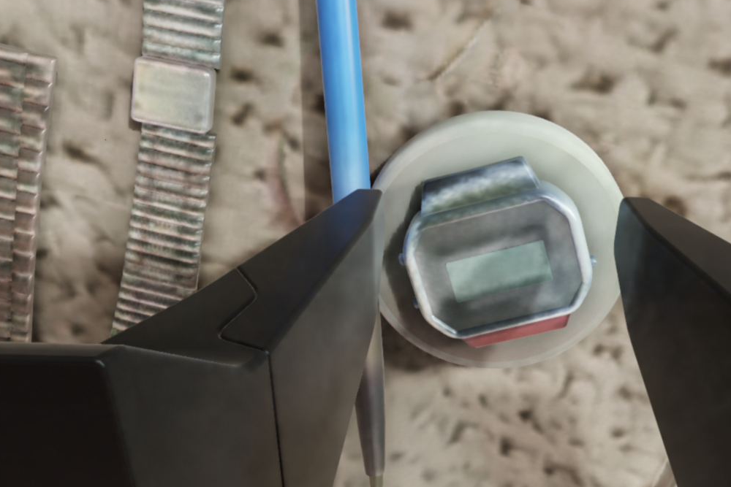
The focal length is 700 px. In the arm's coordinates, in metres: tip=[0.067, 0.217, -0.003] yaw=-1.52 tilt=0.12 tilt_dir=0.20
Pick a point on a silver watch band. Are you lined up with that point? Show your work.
Silver watch band: pixel (178, 67)
Spot straight below the gripper: (495, 180)
Offset right in the picture ≈ -0.062 m
Offset up in the picture ≈ 0.018 m
Picture right, in the arm's axes = (cos(yaw), sin(yaw)) = (cos(-1.52), sin(-1.52)) = (0.051, -0.999)
Picture up, in the arm's axes = (-sin(yaw), cos(yaw)) = (0.999, 0.051)
Move = offset right · picture right + offset up · picture up = -0.062 · (0.051, -0.999) + 0.018 · (0.999, 0.051) = (0.015, 0.063) m
Target = tip + move = (0.067, 0.217) + (0.015, 0.063) = (0.082, 0.280) m
Distance to move = √(0.015² + 0.063²) = 0.065 m
Lined up (within 0.02 m)? 0.065 ≥ 0.02, so no
